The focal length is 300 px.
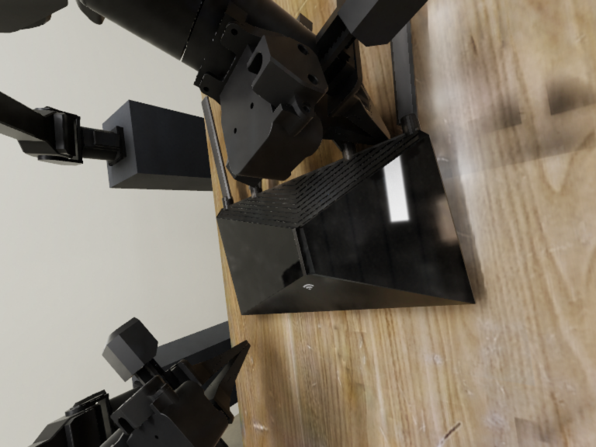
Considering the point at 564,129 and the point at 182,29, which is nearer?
the point at 182,29

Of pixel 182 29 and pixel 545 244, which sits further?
pixel 545 244

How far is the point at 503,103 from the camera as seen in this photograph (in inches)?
7.95

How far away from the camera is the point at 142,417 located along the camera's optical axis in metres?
0.211

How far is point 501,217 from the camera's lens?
20.7cm

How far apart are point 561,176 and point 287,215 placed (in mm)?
210

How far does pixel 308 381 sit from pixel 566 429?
8.84 inches

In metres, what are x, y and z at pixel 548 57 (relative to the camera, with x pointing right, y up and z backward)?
(0.161, 0.107, -0.185)

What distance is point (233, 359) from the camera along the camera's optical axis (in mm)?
330

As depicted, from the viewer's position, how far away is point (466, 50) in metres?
0.215

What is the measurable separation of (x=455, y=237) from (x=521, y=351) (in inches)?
3.65

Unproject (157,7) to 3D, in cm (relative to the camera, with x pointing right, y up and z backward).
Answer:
(-6.7, 10.4, -15.1)

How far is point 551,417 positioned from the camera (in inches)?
7.65

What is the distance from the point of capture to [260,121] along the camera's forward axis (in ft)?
0.482

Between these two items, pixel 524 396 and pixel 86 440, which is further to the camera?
pixel 86 440

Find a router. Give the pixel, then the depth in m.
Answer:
(380, 244), 0.236 m

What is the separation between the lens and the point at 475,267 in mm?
220

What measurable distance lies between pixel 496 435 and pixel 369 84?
0.980 feet
